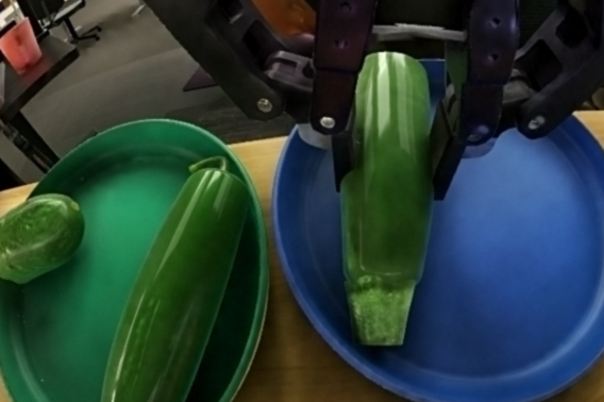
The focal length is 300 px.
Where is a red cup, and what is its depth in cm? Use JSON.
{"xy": [18, 37], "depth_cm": 29.8}
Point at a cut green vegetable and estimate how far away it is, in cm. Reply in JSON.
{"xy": [393, 95], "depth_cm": 12.0}
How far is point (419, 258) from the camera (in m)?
0.095
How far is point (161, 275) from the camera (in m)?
0.084
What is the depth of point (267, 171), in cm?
15.7
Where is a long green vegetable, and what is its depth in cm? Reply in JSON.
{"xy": [208, 210], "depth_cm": 10.0}
